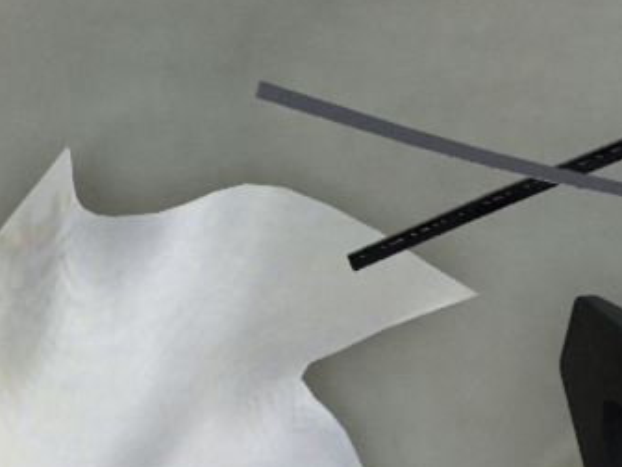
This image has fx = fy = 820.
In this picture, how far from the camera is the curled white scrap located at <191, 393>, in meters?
0.128
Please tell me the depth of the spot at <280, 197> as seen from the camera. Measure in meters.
0.135
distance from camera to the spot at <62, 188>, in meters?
0.124
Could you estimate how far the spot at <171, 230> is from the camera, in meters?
0.123
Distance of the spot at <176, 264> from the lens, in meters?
0.125
